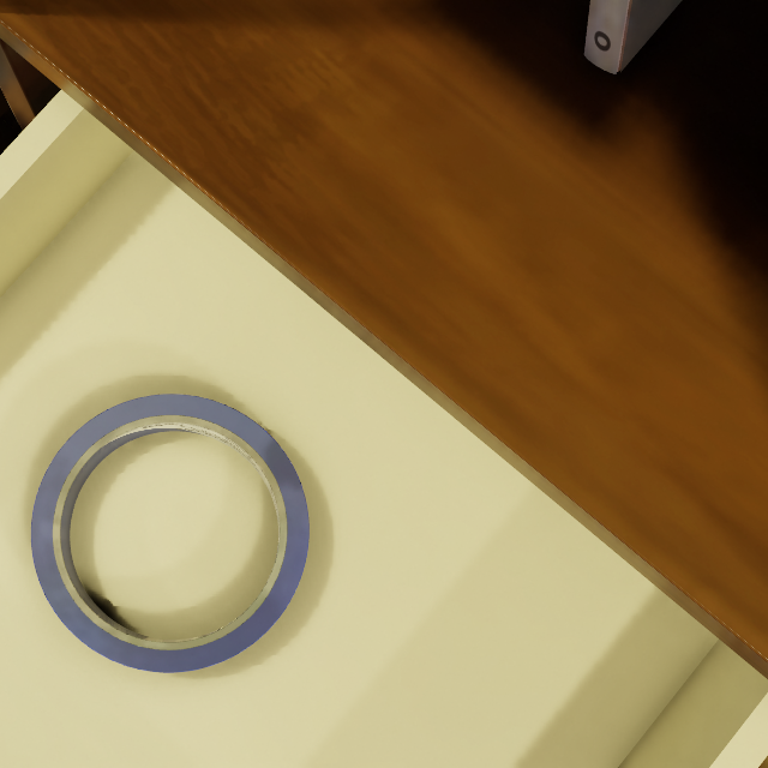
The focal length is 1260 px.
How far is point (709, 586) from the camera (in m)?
0.335
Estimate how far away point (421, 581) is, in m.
0.457
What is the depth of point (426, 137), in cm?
35.6
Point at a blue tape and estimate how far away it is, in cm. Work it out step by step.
Pixel: (185, 412)
Endpoints: (170, 393), (170, 673)
Apparent size = 673 - 393 = 280 px
Real size ≈ 9.6 cm
Distance = focal length × real size / apparent size = 1260 × 9.6 / 280 = 43.2 cm
